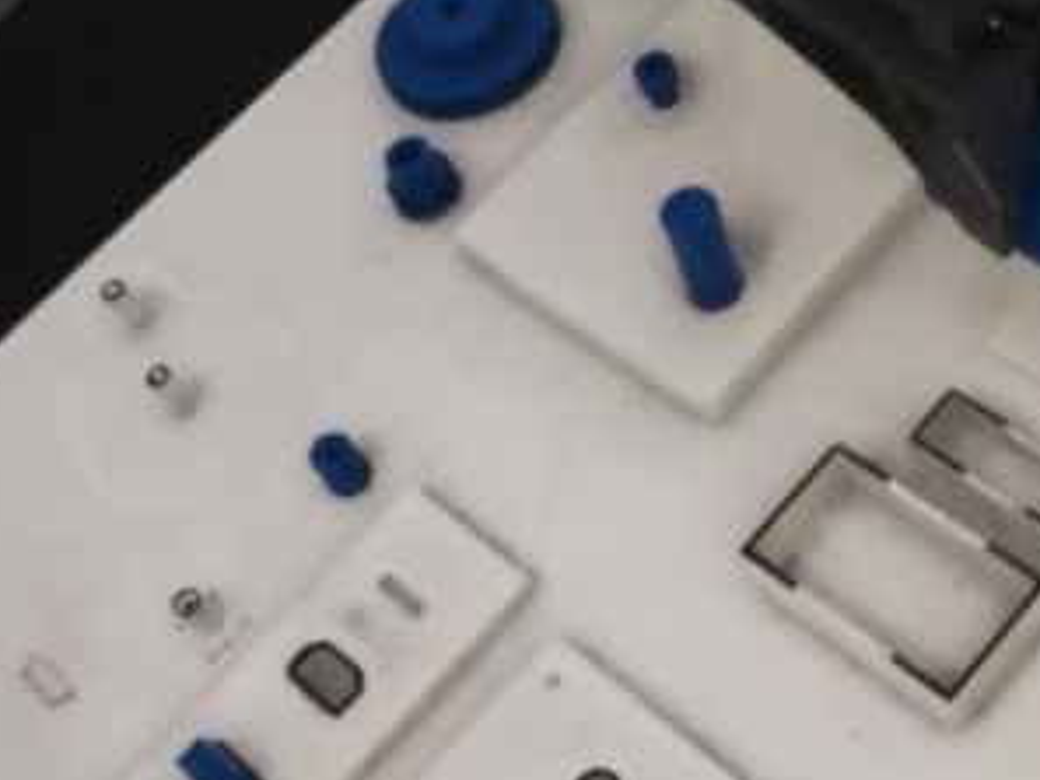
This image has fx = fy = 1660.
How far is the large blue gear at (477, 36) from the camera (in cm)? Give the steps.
Real size ~ 6.1 cm
Opposite edges: (382, 74), (556, 5)
Size in the image = sqrt((556 - 382)**2 + (74 - 5)**2) = 187 px
Depth = focal length * real size / size in the image = 1660 * 6.1 / 187 = 54.1 cm
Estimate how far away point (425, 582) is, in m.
0.449
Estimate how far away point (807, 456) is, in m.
0.450
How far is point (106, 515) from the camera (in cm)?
49.6
